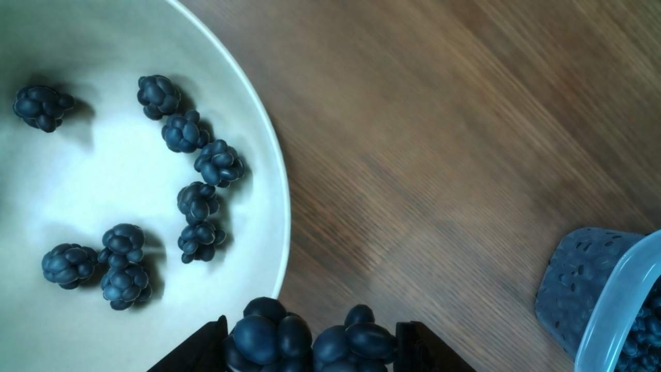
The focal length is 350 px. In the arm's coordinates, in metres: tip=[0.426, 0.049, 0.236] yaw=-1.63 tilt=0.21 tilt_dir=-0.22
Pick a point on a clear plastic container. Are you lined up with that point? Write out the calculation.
Clear plastic container: pixel (609, 299)
Going straight down, the gripper lands at: (310, 214)
Offset right in the image ≈ 0.146 m
Offset up in the image ≈ -0.025 m
Image right, in the arm's axes = (cos(yaw), sin(yaw)) = (cos(-1.63), sin(-1.63)) = (-0.059, -0.998)
Image up, in the arm's axes = (-sin(yaw), cos(yaw)) = (0.998, -0.059)
Move = offset right × image right + offset up × image up = 0.146 × (-0.059, -0.998) + (-0.025) × (0.998, -0.059) = (-0.034, -0.144) m
Target = tip + move = (0.426, 0.049) + (-0.034, -0.144) = (0.392, -0.095) m
Distance to move = √((-0.034)² + (-0.144)²) = 0.148 m
Lined up (within 0.02 m)? 0.148 ≥ 0.02, so no
